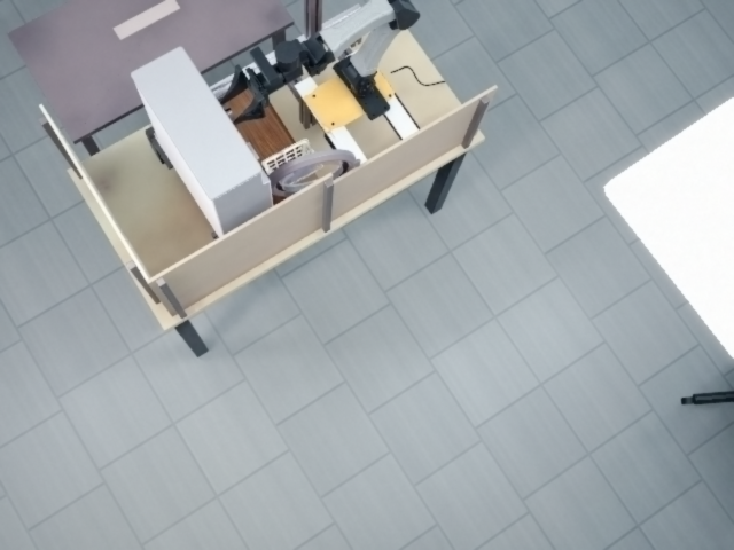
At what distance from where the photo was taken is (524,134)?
12.005ft

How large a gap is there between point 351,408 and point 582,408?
33.91 inches

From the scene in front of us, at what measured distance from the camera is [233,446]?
10.807ft

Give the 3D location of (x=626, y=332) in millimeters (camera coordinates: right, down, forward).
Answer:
(993, 221, 3486)

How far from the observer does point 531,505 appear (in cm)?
330.7

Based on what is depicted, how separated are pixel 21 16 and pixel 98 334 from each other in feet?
4.408

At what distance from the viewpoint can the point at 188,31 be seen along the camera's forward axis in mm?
2874

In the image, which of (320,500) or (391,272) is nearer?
(320,500)

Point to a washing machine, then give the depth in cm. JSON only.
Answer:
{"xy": [200, 141], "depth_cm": 214.2}

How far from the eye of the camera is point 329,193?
2398 millimetres

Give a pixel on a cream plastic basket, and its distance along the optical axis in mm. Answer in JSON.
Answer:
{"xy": [288, 149], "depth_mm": 2600}

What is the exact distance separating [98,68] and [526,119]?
1705mm

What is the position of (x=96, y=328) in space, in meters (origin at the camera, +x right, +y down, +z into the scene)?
(-0.997, 0.197, 3.367)

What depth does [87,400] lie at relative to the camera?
3.302m

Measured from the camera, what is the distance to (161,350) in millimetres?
3362

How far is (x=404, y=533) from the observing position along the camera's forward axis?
10.685 ft

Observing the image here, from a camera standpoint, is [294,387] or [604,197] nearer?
[294,387]

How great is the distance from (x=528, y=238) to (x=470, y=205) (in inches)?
10.15
